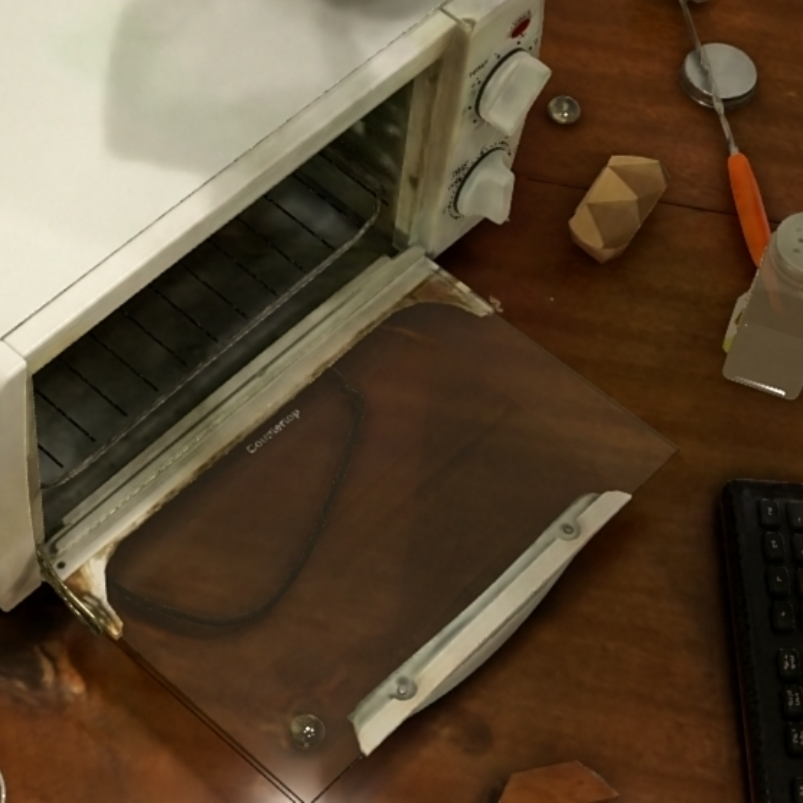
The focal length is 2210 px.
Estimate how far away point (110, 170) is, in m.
0.964
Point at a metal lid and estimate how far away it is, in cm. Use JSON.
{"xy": [735, 80], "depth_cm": 127.3}
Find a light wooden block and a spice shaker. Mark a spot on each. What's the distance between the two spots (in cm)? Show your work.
Light wooden block: at (632, 178), depth ≈ 120.8 cm
Spice shaker: at (789, 342), depth ≈ 112.4 cm
Gap in the image plane ≈ 11.3 cm
Depth gap = 120.8 - 112.4 = 8.4 cm
Total distance = sqrt(gap in the image plane^2 + depth gap^2) = sqrt(11.3^2 + 8.4^2) = 14.1 cm
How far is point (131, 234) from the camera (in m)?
0.944
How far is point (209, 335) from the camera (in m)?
1.084
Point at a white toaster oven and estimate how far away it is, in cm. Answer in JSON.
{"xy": [78, 251], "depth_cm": 93.8}
